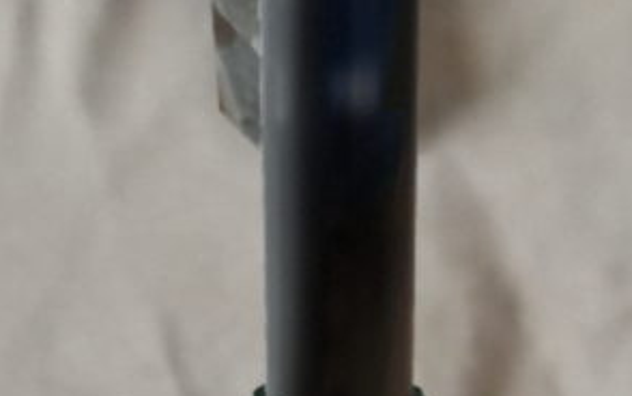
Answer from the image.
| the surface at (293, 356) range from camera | 0.08 metres |
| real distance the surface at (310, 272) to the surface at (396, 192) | 0.01 metres |
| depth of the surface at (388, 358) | 0.08 metres |
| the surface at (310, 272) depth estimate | 0.07 metres |
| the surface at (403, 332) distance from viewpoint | 0.08 metres |
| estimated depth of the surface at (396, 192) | 0.08 metres |
